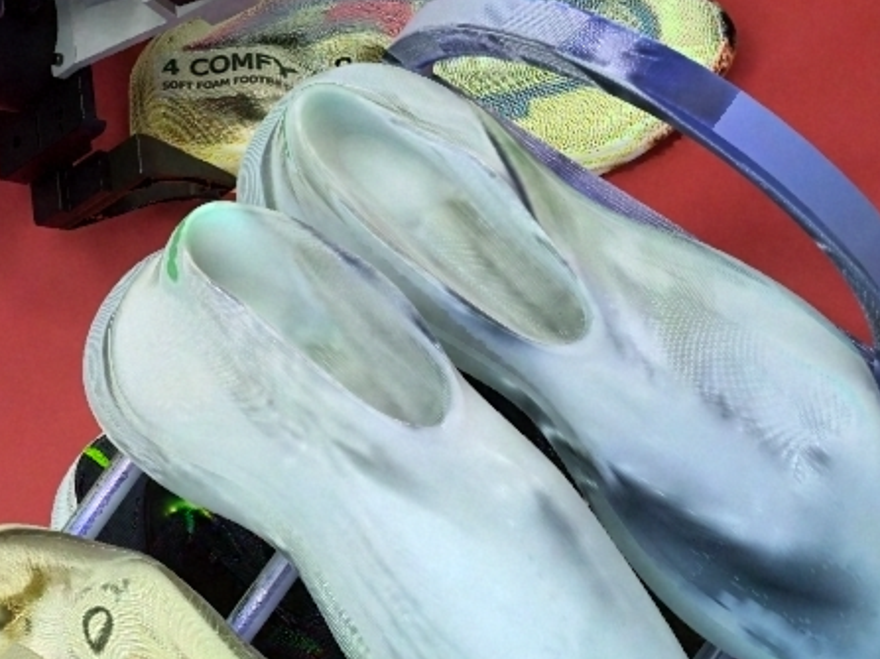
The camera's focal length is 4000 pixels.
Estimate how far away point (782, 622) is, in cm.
129.6
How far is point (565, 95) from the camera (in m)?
1.75
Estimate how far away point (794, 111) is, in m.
1.77
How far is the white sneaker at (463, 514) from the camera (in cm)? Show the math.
Actual span ≈ 9.2 cm
Edge pixels: (336, 642), (533, 445)
Apparent span = √((533 − 336)² + (642 − 445)²) = 279 px
Distance = focal length × actual span / apparent span = 4000 × 9.2 / 279 = 131.9 cm
